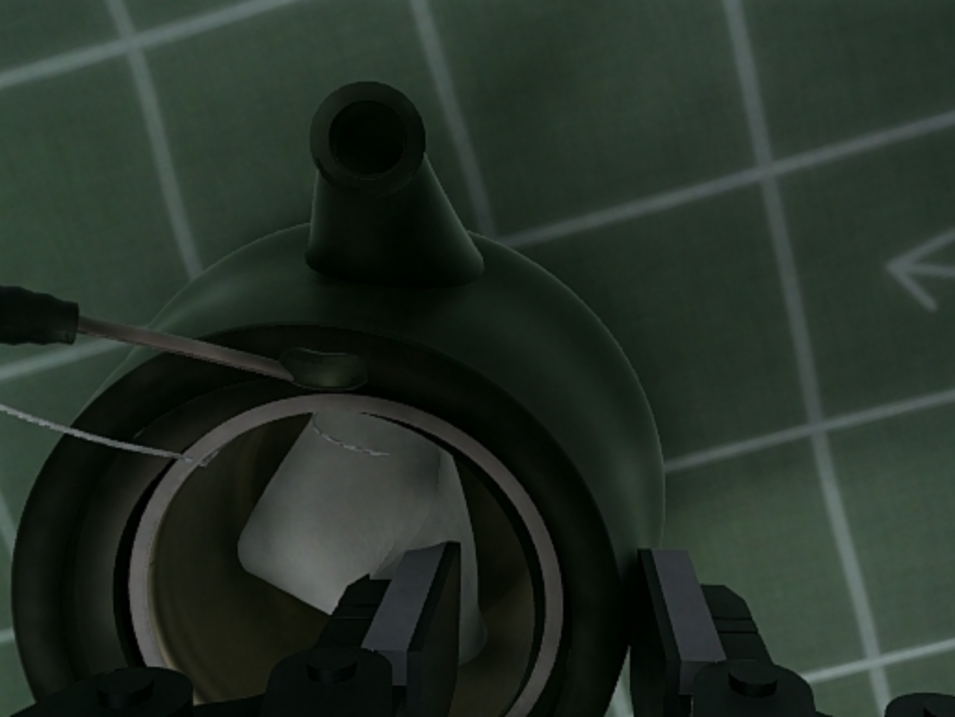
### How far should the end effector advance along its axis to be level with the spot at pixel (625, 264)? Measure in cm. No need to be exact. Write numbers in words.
five centimetres

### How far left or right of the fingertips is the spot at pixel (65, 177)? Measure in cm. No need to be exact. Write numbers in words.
left: eight centimetres

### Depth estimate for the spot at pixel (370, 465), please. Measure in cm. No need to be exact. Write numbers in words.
sixteen centimetres

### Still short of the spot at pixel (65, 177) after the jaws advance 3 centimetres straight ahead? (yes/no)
yes

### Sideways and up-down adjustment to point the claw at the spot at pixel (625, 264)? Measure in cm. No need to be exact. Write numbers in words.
right: one centimetre and up: four centimetres

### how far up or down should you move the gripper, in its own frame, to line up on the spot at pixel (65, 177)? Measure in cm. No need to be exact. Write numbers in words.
up: six centimetres

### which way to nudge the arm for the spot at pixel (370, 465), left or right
left

